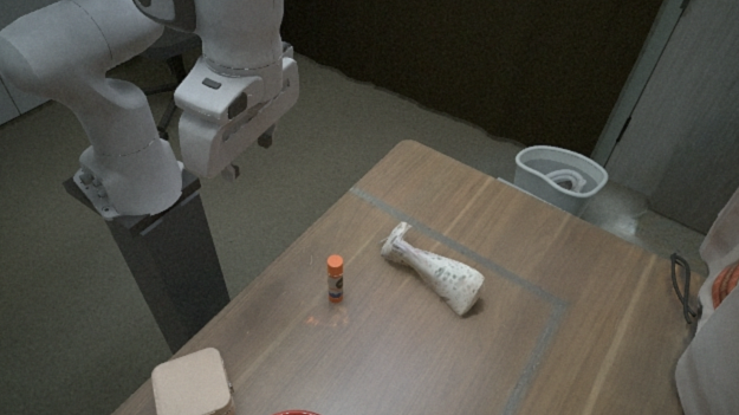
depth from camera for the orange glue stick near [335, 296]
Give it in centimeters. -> 87.2 cm
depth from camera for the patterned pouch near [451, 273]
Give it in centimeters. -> 87.3 cm
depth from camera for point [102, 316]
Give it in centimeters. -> 182.8 cm
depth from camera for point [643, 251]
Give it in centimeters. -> 99.2 cm
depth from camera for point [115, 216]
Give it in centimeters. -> 97.0 cm
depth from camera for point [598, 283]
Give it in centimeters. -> 93.8 cm
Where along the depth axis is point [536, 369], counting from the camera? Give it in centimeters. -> 82.0 cm
